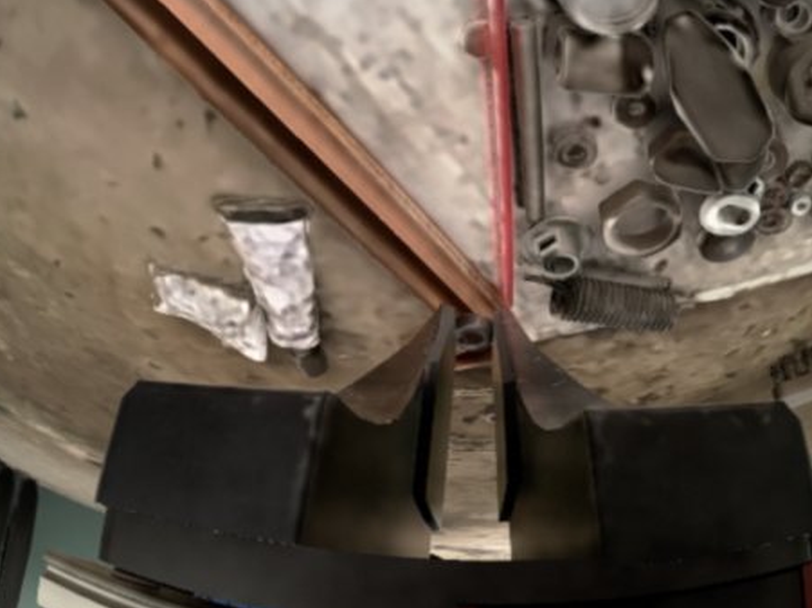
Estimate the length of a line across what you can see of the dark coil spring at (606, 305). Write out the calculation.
Real size ≈ 1.6 cm
Edges: (603, 325), (610, 280)
Size in the image = √((610 - 603)² + (325 - 280)²) = 46 px
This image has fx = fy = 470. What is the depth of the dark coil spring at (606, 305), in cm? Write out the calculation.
Distance from the camera = focal length · real size / size in the image = 470 · 1.6 / 46 = 16.3 cm
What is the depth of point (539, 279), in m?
0.15
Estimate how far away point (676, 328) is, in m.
0.19
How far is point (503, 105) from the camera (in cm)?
10.5
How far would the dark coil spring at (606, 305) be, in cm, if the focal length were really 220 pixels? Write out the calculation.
Distance from the camera = focal length · real size / size in the image = 220 · 1.6 / 46 = 7.7 cm
